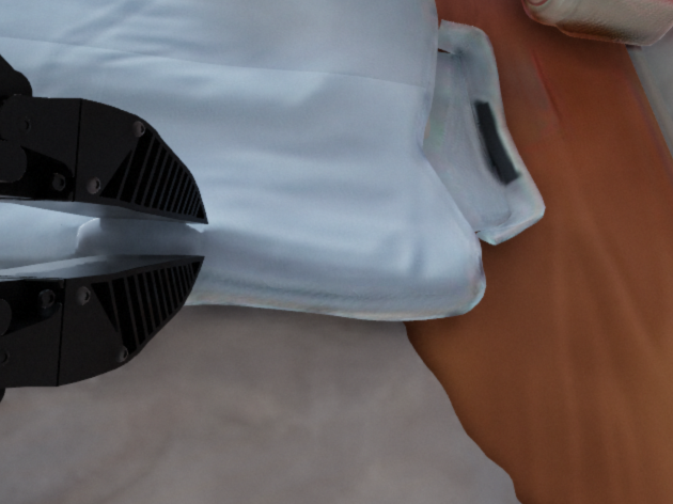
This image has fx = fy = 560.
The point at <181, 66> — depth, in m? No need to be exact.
0.25 metres
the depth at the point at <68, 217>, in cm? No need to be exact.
19 centimetres
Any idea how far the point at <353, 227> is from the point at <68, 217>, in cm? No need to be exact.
10 centimetres
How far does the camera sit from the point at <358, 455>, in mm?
236 millimetres
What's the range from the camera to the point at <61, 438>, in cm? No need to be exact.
22 centimetres
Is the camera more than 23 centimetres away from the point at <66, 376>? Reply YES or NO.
NO
